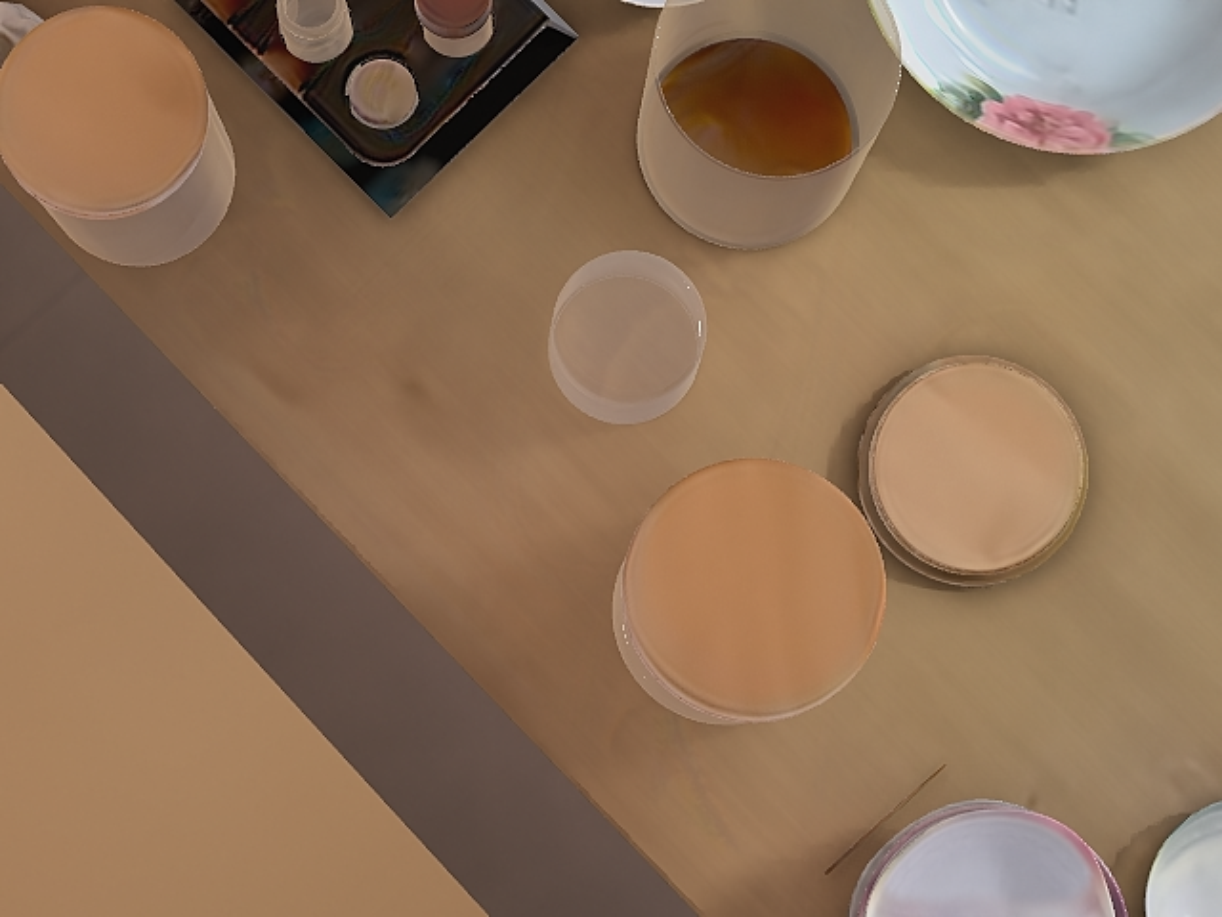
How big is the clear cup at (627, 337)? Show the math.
Actual size ≈ 6.4 cm
Edges: (553, 316), (700, 358)
Apparent size = √((700 − 553)² + (358 − 316)²) = 153 px
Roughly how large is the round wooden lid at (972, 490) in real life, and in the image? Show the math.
Actual size ≈ 10.1 cm
Edges: (972, 355), (972, 586)
Apparent size = 586 − 355 = 231 px
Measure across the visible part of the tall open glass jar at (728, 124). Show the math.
Actual size ≈ 10.3 cm
Edges: (637, 124), (884, 124)
Apparent size = 884 − 637 = 247 px
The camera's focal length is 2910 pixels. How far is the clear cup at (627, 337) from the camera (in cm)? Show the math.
Depth = focal length × actual size ÷ apparent size = 2910 × 6.4 ÷ 153 = 121.7 cm
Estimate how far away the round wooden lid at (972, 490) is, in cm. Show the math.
Depth = focal length × actual size ÷ apparent size = 2910 × 10.1 ÷ 231 = 127.2 cm
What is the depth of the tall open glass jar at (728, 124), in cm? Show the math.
Depth = focal length × actual size ÷ apparent size = 2910 × 10.3 ÷ 247 = 121.3 cm
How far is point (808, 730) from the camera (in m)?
1.267
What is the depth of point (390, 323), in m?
1.281
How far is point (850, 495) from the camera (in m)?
1.279
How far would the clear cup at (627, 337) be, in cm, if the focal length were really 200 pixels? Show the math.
Depth = focal length × actual size ÷ apparent size = 200 × 6.4 ÷ 153 = 8.4 cm
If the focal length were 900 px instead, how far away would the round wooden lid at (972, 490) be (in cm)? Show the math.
Depth = focal length × actual size ÷ apparent size = 900 × 10.1 ÷ 231 = 39.4 cm
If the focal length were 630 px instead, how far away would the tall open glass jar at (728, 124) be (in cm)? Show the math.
Depth = focal length × actual size ÷ apparent size = 630 × 10.3 ÷ 247 = 26.3 cm
